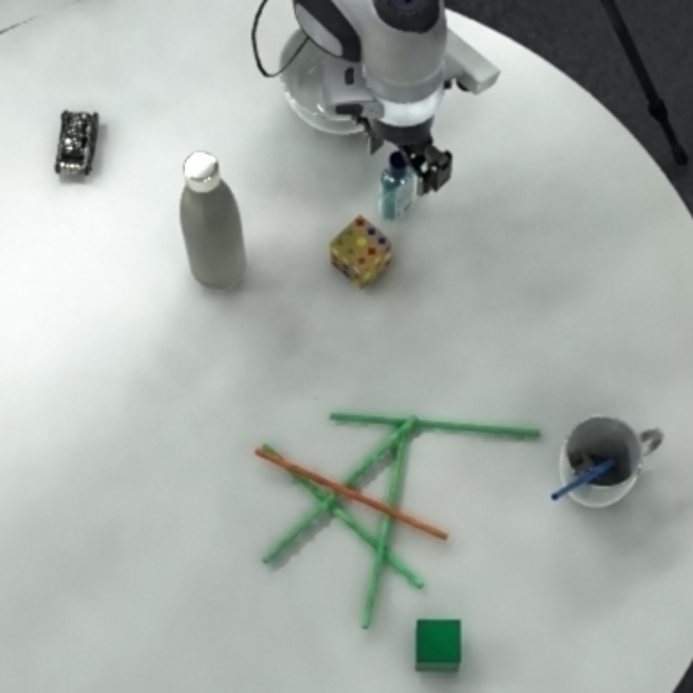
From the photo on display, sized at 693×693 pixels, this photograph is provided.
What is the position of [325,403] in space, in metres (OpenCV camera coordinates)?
(-0.024, 0.067, 2.078)

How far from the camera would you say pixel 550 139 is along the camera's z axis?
2221 millimetres

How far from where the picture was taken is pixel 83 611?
1.98 m

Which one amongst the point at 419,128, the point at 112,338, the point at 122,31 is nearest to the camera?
the point at 419,128

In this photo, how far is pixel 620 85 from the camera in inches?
122.45

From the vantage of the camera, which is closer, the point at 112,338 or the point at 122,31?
the point at 112,338

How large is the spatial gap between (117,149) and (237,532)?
524mm

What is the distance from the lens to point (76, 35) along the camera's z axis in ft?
7.49

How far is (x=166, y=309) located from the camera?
6.979 feet

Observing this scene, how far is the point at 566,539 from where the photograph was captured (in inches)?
79.04

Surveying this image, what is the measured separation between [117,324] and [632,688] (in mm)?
747

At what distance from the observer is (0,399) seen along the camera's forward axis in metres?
2.08

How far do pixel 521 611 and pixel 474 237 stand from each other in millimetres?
477

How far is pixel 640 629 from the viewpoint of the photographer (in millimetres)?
1964

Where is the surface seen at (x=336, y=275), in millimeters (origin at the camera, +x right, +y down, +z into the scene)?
(-12, -86, 2145)

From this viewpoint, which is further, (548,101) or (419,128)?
(548,101)

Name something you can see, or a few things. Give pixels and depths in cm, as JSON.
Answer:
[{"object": "patterned cube", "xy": [358, 259], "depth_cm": 209.3}, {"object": "grey metal bottle", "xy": [205, 230], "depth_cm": 198.6}, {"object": "green cube", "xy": [447, 641], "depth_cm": 190.9}]

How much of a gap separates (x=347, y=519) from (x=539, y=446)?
0.24 metres
